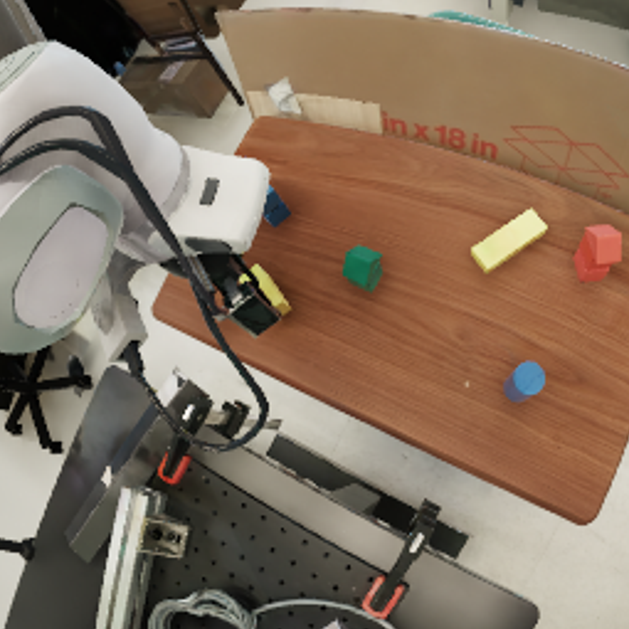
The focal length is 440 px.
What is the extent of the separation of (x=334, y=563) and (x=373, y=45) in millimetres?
569

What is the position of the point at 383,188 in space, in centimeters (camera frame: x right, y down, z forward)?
(8.7, -15.4, 51.8)

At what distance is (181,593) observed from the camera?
15.82 inches

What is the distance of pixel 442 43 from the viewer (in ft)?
1.34

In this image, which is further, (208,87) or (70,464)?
(208,87)

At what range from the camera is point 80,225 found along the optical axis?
0.20 m

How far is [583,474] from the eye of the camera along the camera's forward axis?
0.36m

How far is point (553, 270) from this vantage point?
0.43 meters

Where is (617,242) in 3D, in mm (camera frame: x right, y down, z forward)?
(292, -73, 348)

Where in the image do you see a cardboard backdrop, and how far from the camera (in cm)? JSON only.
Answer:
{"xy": [620, 149], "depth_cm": 38.4}

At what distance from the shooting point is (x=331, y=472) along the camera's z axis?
1123 millimetres

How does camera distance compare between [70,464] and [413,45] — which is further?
[70,464]

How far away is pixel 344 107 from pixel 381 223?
191 mm

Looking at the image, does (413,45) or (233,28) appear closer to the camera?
(413,45)

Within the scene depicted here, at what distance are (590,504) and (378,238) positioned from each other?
0.37 metres

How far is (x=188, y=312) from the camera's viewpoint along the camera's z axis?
54.4cm

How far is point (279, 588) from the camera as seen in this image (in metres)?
0.38

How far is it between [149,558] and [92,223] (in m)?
0.39

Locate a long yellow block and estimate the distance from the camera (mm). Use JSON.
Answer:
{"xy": [521, 238], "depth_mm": 437}
